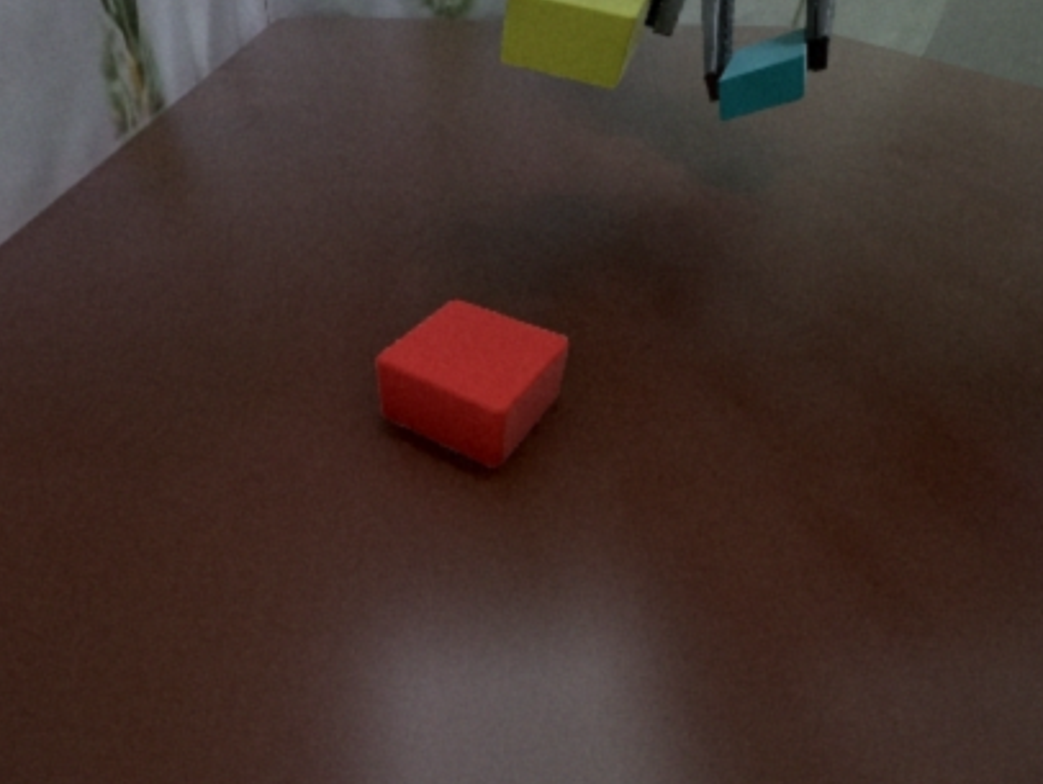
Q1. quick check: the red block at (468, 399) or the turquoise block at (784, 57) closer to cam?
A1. the red block

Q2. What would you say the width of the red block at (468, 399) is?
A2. around 3.4cm

